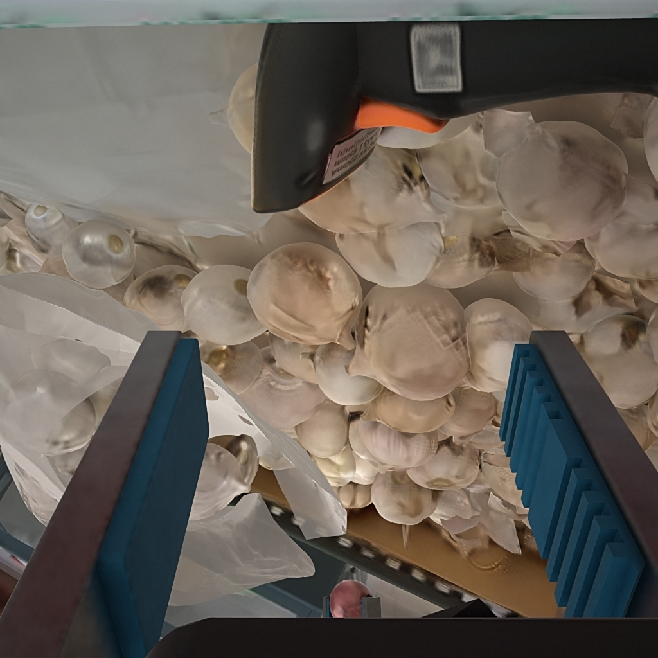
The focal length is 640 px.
[request] If the gripper moves 400 millimeters in the direction it points, is it still short of the garlic bulb @ (331, 293), or not? Return JSON.
[reply] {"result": false}
[request] What's the distance from the claw tips to the heaped garlic bulb @ (97, 265), in mm? Return JSON.
[reply] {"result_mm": 334}
[request] Determine if the end effector, advanced 100 millimeters along its pointing direction, would still be short of pixel (552, 195). Return JSON.
[reply] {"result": true}
[request] How far left or right should I steer the arm to line up with the garlic bulb @ (331, 293), in mm? Return JSON. Use signs: + is right.
[reply] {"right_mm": -3}
[request] If the end effector travels 110 millimeters straight along where it's pointed, does it stop short of pixel (520, 173)? Return JSON.
[reply] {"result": true}
[request] The distance from the gripper fingertips to pixel (657, 31) is what, in mm? Return JSON.
[reply] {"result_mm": 120}
[request] Which way is pixel (520, 173) from the fingertips, left or right, and how far, in mm? Return JSON. Count right as positive.
[reply] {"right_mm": 74}
[request] Pixel (552, 195) sideways from the fingers: how far, in mm? Return JSON. Positive means right.
[reply] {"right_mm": 87}
